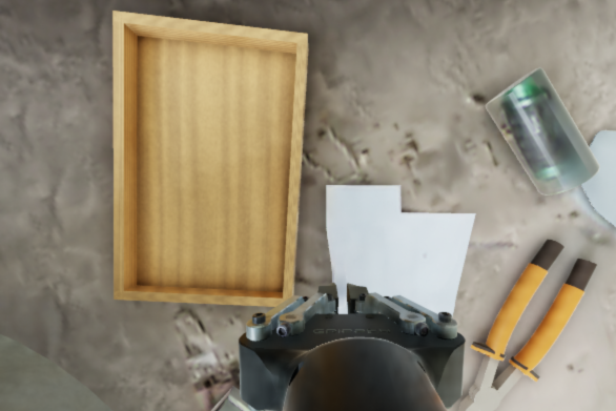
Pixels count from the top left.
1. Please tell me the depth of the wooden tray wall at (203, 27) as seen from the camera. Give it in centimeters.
22.6 cm
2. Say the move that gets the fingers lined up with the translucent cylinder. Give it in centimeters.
right 16.4 cm / up 12.4 cm
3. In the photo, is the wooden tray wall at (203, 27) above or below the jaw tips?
above
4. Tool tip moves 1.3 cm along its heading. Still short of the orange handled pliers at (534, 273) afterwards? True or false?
true
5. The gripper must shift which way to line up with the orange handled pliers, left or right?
right
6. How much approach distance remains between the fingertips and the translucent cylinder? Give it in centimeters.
1.8 cm
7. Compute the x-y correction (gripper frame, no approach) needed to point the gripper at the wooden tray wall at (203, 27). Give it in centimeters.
left 10.8 cm / up 20.5 cm
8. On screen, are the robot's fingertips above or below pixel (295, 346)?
above
